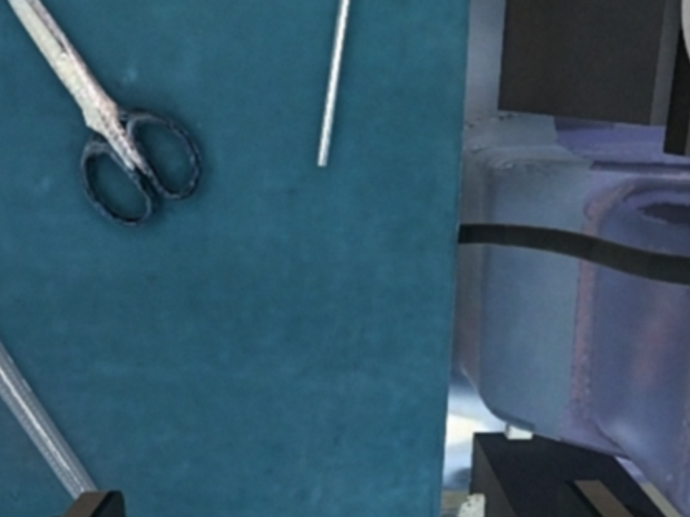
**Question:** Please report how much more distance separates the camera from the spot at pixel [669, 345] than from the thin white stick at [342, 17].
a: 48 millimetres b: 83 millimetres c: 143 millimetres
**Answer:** b

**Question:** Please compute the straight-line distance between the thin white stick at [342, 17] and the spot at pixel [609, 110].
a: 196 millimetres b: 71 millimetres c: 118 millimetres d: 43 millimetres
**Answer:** a

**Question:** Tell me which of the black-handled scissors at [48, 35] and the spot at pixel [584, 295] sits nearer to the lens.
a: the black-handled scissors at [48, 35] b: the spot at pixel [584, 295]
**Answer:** a

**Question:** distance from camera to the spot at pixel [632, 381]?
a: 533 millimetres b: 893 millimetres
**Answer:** a

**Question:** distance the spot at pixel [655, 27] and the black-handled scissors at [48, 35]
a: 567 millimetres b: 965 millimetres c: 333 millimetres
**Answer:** c

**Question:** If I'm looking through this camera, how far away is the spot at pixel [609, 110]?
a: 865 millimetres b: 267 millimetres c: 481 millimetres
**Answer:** c

